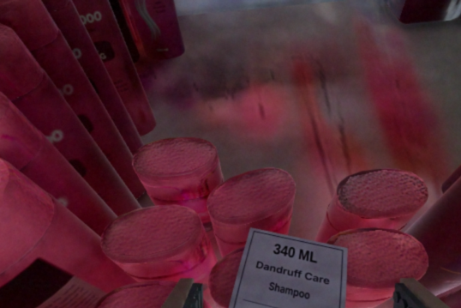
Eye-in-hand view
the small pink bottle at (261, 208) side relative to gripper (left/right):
Left.
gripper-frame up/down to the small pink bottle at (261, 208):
Up: 0.02 metres.
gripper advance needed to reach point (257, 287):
0.01 metres.
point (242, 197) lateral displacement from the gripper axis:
Left: 0.02 metres.
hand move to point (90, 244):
Left: 0.08 metres, up: 0.01 metres, forward: 0.03 metres.
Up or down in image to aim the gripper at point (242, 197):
Up.
